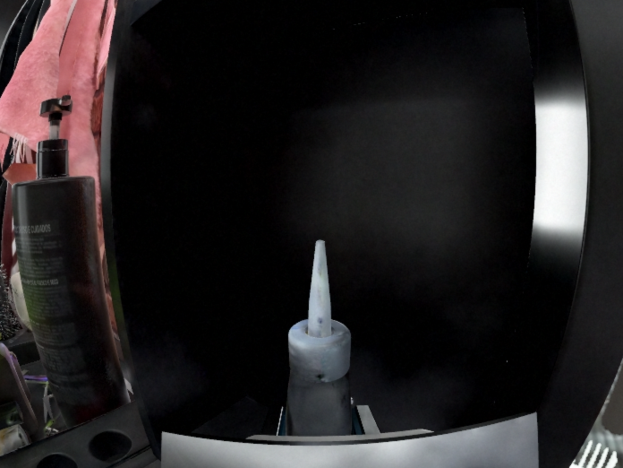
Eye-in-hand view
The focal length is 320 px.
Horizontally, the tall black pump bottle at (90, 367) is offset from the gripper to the left.
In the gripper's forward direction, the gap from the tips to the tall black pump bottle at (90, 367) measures four inches.
